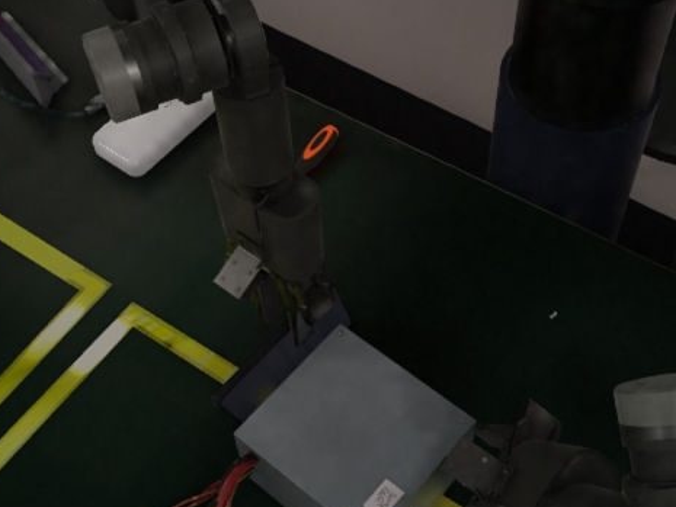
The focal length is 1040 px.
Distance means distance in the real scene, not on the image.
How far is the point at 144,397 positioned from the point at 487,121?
4.436 ft

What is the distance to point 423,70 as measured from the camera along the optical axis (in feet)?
7.477

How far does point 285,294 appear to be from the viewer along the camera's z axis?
833 mm

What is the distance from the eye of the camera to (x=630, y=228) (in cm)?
200.7

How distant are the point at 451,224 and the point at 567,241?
122 mm

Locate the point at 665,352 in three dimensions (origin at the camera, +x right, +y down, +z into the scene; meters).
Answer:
(0.315, 0.095, 1.007)

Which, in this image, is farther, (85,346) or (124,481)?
(85,346)

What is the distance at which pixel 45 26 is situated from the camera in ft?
4.292

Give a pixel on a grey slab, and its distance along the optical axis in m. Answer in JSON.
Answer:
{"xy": [32, 64], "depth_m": 1.193}

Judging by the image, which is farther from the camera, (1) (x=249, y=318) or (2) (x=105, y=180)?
(2) (x=105, y=180)

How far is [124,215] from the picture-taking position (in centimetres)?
112.9

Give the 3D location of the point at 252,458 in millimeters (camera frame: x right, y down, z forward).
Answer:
(-72, 172, 873)

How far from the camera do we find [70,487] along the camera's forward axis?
95.1 centimetres

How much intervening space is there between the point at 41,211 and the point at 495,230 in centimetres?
49.3

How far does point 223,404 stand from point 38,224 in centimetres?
36.5

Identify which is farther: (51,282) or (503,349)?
(51,282)

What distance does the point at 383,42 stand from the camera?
2334 mm

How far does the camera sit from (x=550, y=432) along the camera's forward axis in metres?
0.759
